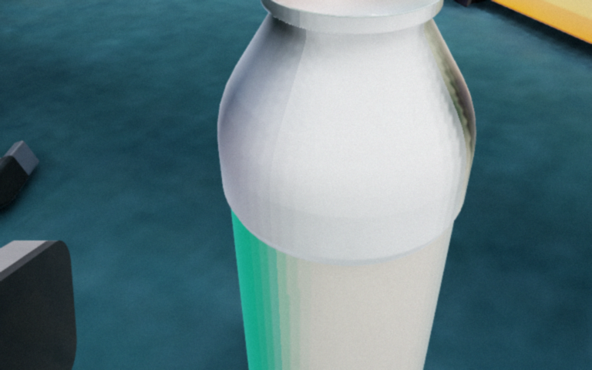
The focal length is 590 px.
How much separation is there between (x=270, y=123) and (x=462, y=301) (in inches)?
4.94

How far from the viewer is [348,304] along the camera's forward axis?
8.7 cm

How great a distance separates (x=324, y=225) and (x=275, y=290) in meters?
0.019

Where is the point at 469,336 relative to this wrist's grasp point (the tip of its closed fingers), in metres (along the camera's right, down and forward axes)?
(0.043, 0.026, 0.069)

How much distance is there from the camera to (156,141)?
0.246 m

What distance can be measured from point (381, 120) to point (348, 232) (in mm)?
15

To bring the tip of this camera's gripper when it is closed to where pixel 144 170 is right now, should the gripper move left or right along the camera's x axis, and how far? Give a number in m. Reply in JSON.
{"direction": "left", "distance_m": 0.066}

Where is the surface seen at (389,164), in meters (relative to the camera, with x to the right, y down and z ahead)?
(0.011, -0.002, 0.072)

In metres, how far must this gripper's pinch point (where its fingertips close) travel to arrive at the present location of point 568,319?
0.106

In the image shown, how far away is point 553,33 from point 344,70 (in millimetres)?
300

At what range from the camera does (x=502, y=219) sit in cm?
20.8

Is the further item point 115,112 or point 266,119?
point 115,112

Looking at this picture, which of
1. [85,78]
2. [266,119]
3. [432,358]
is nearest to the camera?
[266,119]

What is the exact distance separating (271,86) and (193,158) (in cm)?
16.7

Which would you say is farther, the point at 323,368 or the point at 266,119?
the point at 323,368

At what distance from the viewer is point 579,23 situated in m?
0.301

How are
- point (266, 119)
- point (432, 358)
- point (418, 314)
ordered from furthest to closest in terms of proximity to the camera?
point (432, 358) > point (418, 314) > point (266, 119)

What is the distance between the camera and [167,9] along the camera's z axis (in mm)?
356

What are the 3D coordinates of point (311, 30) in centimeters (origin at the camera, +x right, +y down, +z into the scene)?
(0.2, -1.8, 7.0)

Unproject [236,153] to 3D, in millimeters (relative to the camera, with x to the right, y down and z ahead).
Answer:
(-8, -4, 79)

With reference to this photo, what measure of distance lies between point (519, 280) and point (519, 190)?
1.84 inches

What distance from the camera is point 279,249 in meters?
0.084

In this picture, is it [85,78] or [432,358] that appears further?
[85,78]

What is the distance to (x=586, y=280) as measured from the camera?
7.29 inches

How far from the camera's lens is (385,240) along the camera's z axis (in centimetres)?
7.8

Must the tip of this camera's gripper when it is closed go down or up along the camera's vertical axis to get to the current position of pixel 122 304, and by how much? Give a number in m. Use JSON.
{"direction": "down", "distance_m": 0.019}

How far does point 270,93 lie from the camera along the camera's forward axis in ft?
0.243
